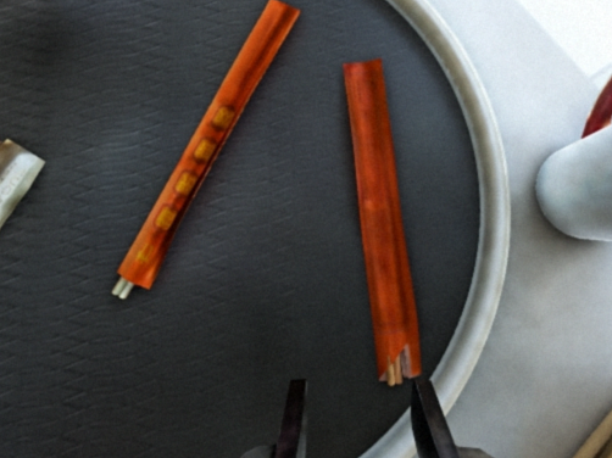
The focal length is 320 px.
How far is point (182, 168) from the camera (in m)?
0.224
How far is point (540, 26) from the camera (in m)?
0.272
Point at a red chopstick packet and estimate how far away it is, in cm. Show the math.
Pixel: (378, 160)
Endpoints: (364, 62), (402, 383)
Size in pixels = √((402 - 364)² + (383 - 62)²) = 323 px
True size ≈ 22.3 cm
Distance = focal length × true size / size in pixels = 320 × 22.3 / 323 = 22.1 cm
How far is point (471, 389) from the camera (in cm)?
23.4
